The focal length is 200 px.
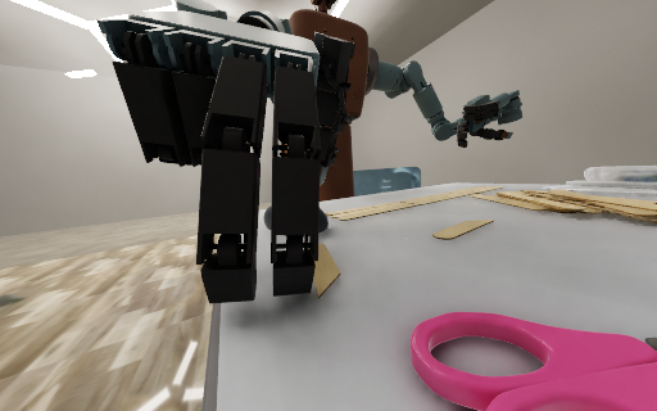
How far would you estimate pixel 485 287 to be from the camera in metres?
0.10

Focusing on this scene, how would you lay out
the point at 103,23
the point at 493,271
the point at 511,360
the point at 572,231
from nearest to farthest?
1. the point at 511,360
2. the point at 103,23
3. the point at 493,271
4. the point at 572,231

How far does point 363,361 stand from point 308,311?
1.35 inches

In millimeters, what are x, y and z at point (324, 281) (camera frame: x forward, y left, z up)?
(114, 3, -45)

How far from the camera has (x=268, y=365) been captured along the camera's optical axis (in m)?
0.07

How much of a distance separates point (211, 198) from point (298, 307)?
2.56 inches

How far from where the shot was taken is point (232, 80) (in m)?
0.09

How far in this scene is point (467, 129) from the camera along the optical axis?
713mm

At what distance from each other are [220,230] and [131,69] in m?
0.09

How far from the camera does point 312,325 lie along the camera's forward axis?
8.5 centimetres

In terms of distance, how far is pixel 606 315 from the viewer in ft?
0.26

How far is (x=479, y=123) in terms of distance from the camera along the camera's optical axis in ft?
2.34

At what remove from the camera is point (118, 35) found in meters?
0.09

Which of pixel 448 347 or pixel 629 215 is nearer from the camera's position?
pixel 448 347

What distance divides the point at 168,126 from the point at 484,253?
0.718 feet

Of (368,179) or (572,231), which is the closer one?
(572,231)

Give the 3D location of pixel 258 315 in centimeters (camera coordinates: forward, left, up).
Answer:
(9.4, 3.3, -5.3)
